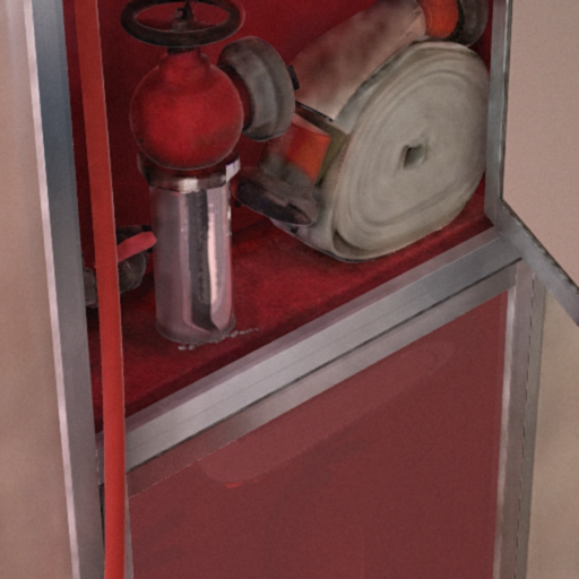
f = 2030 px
depth at point (77, 408): 1.92 metres
the red hydrant valve at (174, 104) to the red hose at (113, 364) straight line: 0.26 metres
the chrome hydrant riser pipe at (190, 252) observed depth: 2.07 metres
